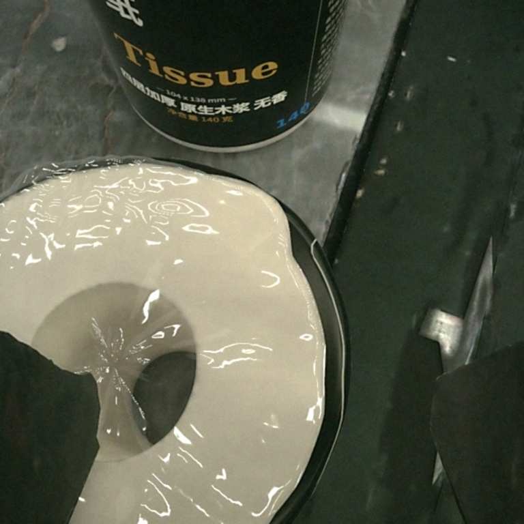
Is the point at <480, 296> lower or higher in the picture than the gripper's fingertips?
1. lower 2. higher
2
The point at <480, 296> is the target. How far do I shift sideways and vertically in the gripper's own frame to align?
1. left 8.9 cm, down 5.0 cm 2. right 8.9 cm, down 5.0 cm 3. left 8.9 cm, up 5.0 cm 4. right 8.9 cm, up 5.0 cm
2
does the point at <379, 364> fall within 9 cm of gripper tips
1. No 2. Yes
1
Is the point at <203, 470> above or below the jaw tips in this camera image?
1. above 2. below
2
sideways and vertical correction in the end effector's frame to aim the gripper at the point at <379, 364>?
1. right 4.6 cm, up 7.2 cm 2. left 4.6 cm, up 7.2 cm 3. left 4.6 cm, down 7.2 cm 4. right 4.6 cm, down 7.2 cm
4
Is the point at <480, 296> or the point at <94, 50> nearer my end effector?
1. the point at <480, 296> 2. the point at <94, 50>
1
